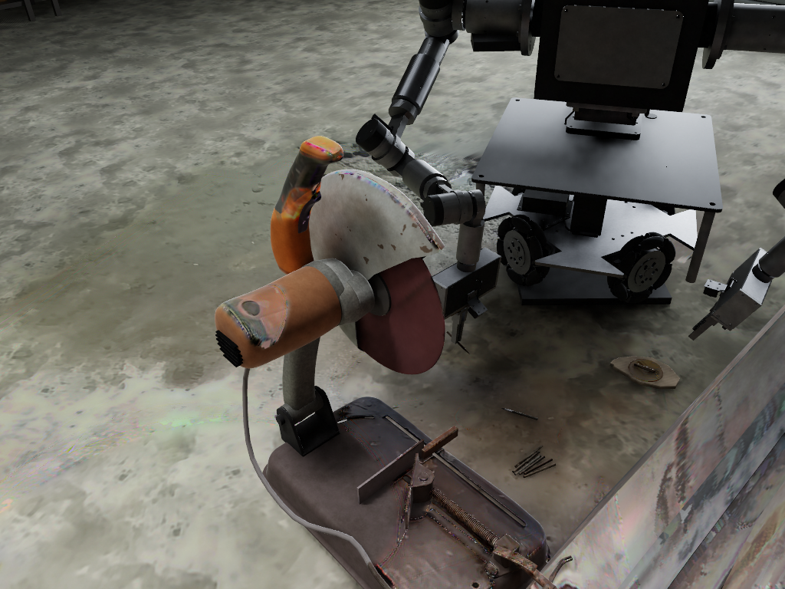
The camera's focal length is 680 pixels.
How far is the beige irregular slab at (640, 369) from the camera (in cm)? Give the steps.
Actual span: about 14.0 cm
Endpoints: (610, 363), (679, 378)
Span in the image = sqrt((679 - 610)^2 + (378 - 363)^2) = 71 px
Distance = focal length * actual span / span in the image = 680 * 14.0 / 71 = 134.1 cm
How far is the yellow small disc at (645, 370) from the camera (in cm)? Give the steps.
Actual span: about 7.0 cm
Endpoints: (628, 370), (662, 370)
Span in the image = 662 - 628 = 34 px
Distance = focal length * actual span / span in the image = 680 * 7.0 / 34 = 140.0 cm
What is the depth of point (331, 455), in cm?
118.1
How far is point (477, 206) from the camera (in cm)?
118.0
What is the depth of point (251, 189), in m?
2.16
